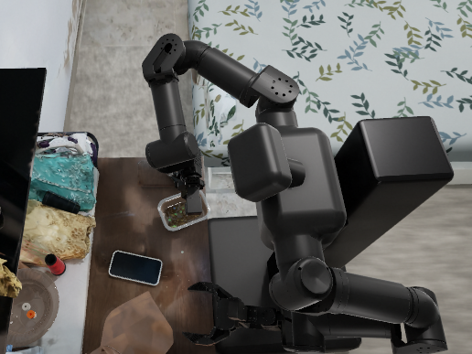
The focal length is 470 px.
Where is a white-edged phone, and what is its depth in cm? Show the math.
Pixel: (141, 267)
Edges: (110, 262), (160, 273)
Size in pixels = √((160 − 110)² + (273 − 262)²) = 51 px
Real size ≈ 16.1 cm
Depth = focal length × real size ÷ size in pixels = 470 × 16.1 ÷ 51 = 148.4 cm
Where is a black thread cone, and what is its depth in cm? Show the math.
Pixel: (51, 199)
Edges: (43, 197), (80, 208)
Size in pixels = √((80 − 43)² + (208 − 197)²) = 39 px
Real size ≈ 11.7 cm
Depth = focal length × real size ÷ size in pixels = 470 × 11.7 ÷ 39 = 141.0 cm
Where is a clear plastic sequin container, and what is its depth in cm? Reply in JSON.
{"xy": [172, 199], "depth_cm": 153.6}
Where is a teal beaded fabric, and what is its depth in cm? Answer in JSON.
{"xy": [53, 172], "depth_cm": 154.0}
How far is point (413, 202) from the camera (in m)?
1.022
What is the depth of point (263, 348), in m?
1.847
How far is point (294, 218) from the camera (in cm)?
98.6
